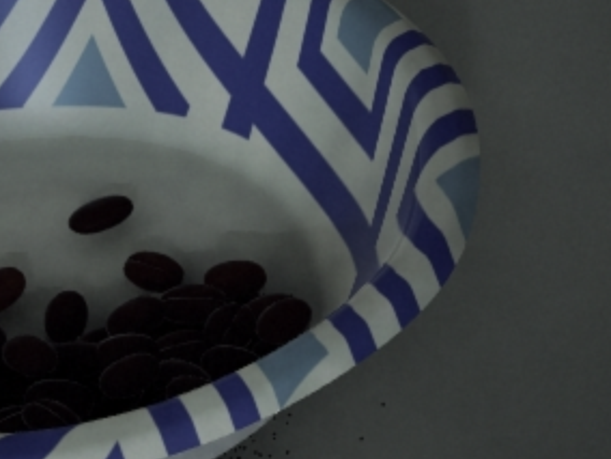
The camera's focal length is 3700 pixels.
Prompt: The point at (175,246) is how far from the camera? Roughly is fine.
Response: 64 centimetres

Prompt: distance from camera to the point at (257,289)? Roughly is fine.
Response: 61 centimetres

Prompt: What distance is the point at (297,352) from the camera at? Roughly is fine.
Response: 56 centimetres

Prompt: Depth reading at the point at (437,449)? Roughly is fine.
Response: 61 centimetres

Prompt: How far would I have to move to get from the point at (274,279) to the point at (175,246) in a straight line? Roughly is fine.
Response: 2 centimetres

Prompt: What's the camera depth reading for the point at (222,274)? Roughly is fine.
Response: 61 centimetres

